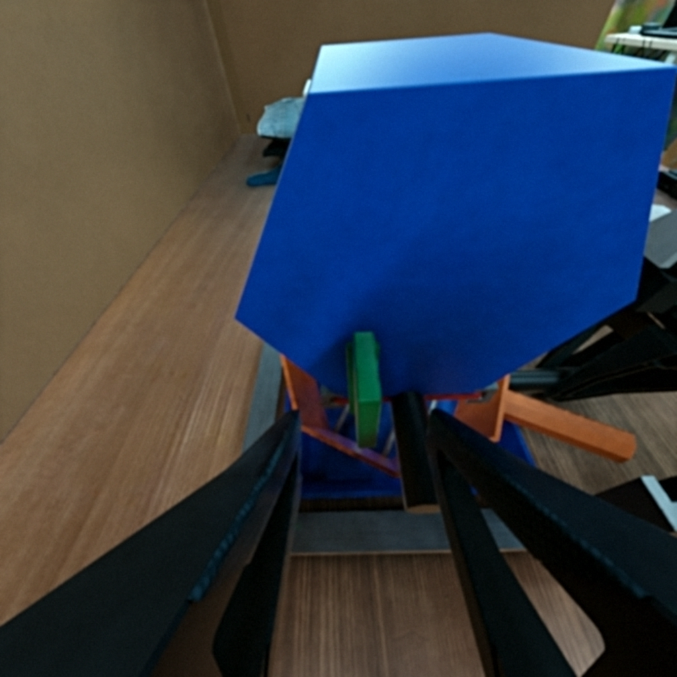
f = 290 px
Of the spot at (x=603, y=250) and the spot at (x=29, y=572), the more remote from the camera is the spot at (x=29, y=572).
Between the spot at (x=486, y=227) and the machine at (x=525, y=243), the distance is 13 mm.
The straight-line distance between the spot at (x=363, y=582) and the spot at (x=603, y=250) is 185 mm.
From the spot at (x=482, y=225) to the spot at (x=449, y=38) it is 88 mm.
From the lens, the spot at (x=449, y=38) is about 104 mm away.
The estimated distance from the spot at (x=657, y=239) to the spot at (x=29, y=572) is 358 mm.
